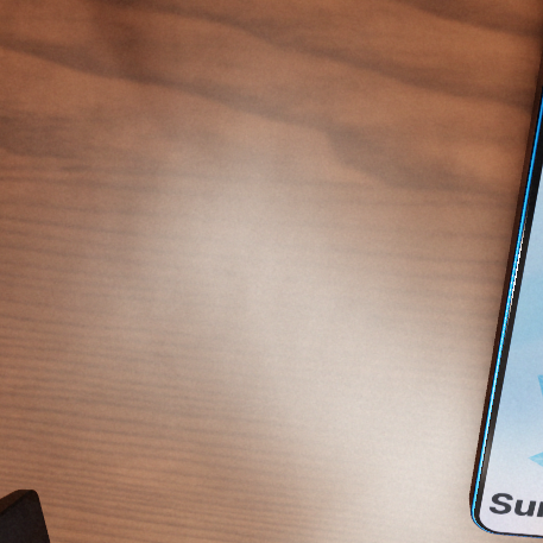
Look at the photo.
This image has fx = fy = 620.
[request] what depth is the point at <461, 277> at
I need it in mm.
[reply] 150mm.
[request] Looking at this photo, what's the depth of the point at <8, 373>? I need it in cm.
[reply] The depth is 18.7cm.
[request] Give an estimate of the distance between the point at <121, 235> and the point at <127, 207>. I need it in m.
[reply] About 0.008m apart.
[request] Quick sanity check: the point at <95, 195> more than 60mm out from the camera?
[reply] Yes
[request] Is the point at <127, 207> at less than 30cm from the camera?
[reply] Yes
